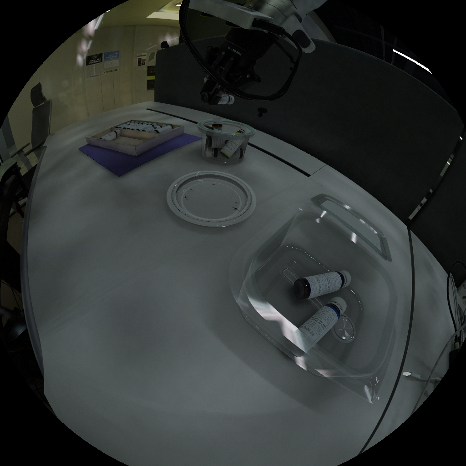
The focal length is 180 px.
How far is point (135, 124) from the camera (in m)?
0.43
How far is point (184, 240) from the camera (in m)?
0.21
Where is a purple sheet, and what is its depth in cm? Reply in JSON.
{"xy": [129, 163], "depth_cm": 30.8}
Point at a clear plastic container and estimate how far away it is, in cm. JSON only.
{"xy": [220, 149], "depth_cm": 31.6}
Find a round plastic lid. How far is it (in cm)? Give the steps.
Pixel: (230, 205)
Opposite edges: (166, 199), (256, 199)
Span in the image = 256 - 166 = 90 px
True span ≈ 13.2 cm
Depth = focal length × true span / span in the image = 180 × 13.2 / 90 = 26.4 cm
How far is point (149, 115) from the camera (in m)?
0.60
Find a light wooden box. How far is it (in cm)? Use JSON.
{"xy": [134, 140], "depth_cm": 39.0}
